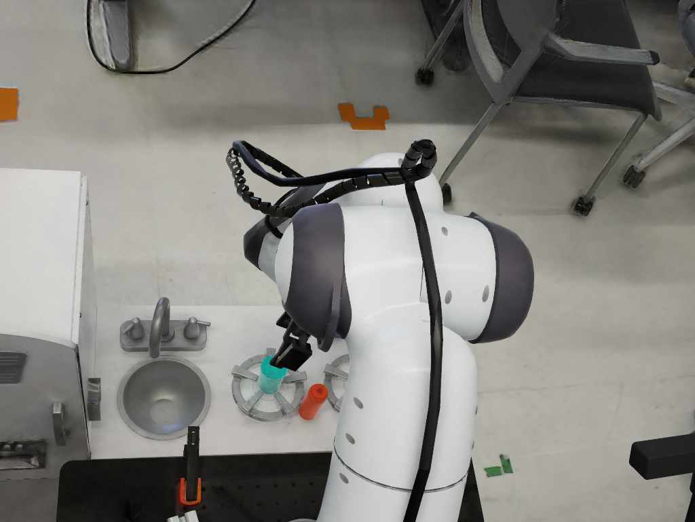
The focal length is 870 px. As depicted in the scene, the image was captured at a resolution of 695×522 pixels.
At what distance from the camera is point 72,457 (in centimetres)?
145.9

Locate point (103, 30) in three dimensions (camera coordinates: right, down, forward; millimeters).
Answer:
(-731, -689, 2621)

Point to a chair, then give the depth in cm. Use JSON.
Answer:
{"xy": [683, 134], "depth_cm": 270.5}

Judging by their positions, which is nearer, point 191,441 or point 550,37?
point 191,441

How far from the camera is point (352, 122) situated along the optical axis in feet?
8.701

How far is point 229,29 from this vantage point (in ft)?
9.083

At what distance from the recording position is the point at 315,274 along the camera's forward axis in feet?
2.236

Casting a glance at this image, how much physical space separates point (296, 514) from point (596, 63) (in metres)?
1.577

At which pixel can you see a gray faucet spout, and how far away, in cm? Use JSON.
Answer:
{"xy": [164, 305], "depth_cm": 147.7}

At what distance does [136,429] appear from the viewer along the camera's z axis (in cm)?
151.4

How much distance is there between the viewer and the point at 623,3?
2.509m

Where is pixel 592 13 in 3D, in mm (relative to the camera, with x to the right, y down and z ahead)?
(682, -688, 2430)

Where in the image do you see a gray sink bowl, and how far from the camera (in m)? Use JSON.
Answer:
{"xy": [158, 413], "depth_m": 1.604}

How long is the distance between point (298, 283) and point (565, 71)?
5.775ft

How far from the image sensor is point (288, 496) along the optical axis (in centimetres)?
123.1

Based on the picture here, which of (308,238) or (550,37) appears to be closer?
(308,238)

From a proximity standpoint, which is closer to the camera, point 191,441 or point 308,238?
point 308,238

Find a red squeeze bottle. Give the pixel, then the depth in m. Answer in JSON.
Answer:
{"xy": [305, 410], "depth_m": 1.564}

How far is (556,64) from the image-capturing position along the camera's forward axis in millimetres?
2273

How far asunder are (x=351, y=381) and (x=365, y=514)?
0.101 meters

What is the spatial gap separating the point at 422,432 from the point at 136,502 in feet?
2.237
